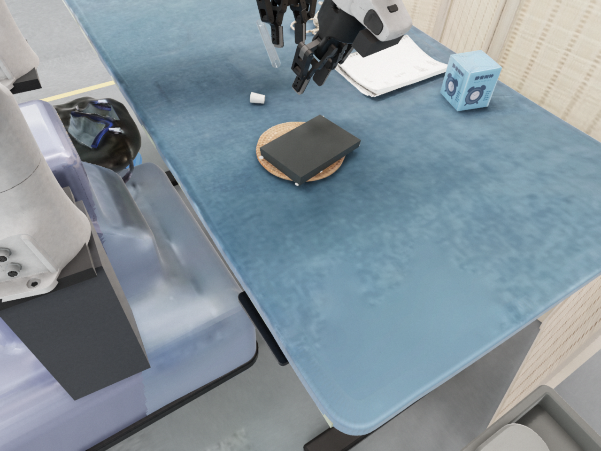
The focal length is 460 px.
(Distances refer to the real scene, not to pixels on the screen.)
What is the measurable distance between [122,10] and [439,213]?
0.927m

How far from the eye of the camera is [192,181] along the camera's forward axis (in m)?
0.748

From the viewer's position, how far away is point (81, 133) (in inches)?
46.47

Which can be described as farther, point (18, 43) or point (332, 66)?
point (18, 43)

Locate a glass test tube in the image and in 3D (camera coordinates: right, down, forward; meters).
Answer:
(267, 44), at (-0.072, -0.398, 1.014)

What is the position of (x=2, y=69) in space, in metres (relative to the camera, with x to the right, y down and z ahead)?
(-0.561, -0.292, 0.864)

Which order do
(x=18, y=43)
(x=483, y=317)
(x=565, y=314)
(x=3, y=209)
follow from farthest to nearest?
(x=565, y=314), (x=18, y=43), (x=483, y=317), (x=3, y=209)

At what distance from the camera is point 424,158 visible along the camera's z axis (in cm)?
81.1

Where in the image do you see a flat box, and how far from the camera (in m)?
[316,136], 0.795 m

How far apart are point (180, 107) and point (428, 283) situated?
564 millimetres

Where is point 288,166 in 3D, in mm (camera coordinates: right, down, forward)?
(-19, -96, 741)

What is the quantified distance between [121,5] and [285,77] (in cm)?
51.3

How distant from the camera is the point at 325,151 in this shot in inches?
30.28

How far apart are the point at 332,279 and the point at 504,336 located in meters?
0.232

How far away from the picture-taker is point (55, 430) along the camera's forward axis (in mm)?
869

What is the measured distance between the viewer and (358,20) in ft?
2.060

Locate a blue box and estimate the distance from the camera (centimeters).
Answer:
(479, 74), 85.5 centimeters

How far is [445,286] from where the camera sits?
0.633m

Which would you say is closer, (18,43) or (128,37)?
(18,43)

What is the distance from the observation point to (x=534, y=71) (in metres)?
1.096
